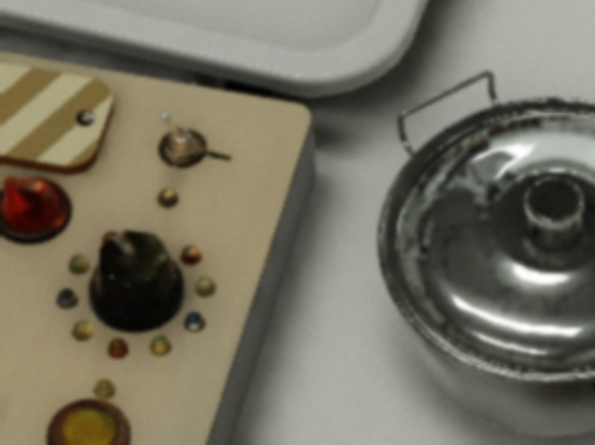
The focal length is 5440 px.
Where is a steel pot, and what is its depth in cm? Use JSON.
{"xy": [528, 413], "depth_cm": 152.3}
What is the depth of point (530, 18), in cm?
163.2
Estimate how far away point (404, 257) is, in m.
1.527
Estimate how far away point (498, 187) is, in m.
1.535
